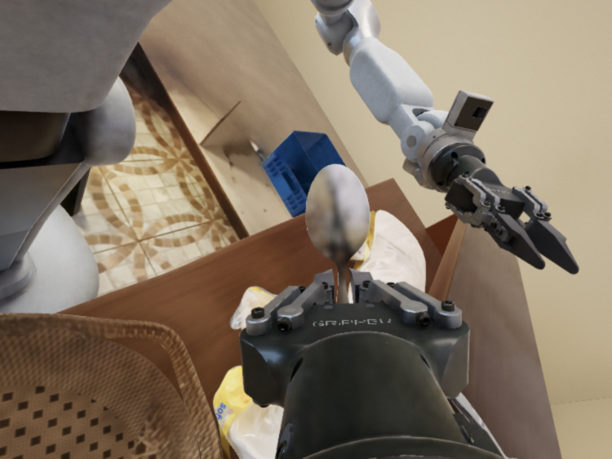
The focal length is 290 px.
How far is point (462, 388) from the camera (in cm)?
11.2
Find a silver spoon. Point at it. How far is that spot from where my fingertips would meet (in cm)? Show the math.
Where the fingertips would meet: pixel (340, 271), depth: about 23.3 cm
Silver spoon: pixel (341, 198), depth: about 18.1 cm
Forward = object depth - fingertip depth = 18.1 - 23.3 = -5.2 cm
Right of the fingertips: about -0.2 cm
Down from the fingertips: about -5.4 cm
Distance = sqrt(forward^2 + right^2 + down^2) = sqrt((-5.2)^2 + (-0.2)^2 + (-5.4)^2) = 7.5 cm
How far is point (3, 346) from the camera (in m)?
0.33
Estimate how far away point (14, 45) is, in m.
0.20
